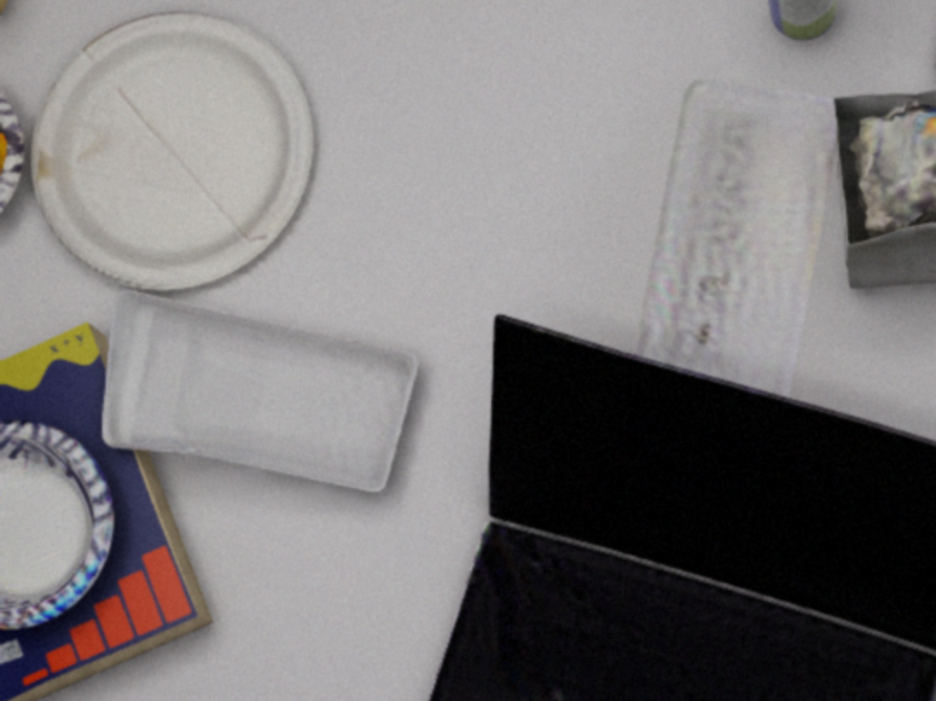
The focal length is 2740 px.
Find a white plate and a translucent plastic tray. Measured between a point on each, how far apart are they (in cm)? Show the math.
White plate: at (192, 108), depth ≈ 212.3 cm
Translucent plastic tray: at (160, 374), depth ≈ 203.8 cm
Difference in the image plane ≈ 20.7 cm
Depth difference = 212.3 − 203.8 = 8.5 cm
Straight-line distance = √(difference in the image plane² + depth difference²) = √(20.7² + 8.5²) = 22.4 cm
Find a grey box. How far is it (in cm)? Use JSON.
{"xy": [898, 186], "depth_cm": 190.3}
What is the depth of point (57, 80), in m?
2.127
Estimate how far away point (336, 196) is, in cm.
209.6
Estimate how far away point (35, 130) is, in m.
2.122
